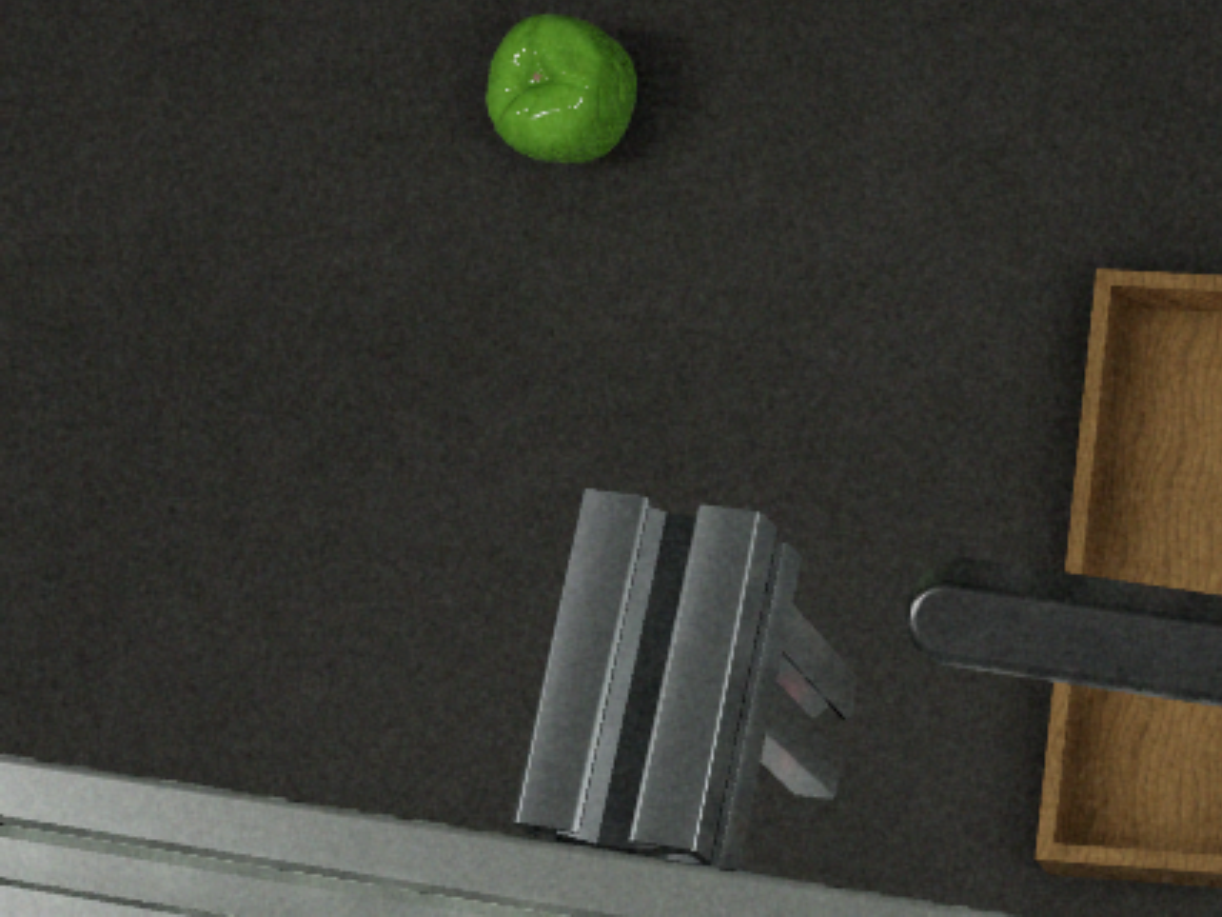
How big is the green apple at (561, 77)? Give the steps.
Actual size ≈ 7.3 cm
Edge pixels: (561, 14), (561, 162)
Size in pixels = 162 - 14 = 148 px
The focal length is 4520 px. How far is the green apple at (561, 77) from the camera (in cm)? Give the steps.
Depth = focal length × actual size / size in pixels = 4520 × 7.3 / 148 = 222.9 cm
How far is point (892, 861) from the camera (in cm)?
213.2
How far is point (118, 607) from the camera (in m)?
2.232
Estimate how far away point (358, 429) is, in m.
2.246
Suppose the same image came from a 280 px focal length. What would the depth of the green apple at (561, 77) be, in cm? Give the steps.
Depth = focal length × actual size / size in pixels = 280 × 7.3 / 148 = 13.8 cm
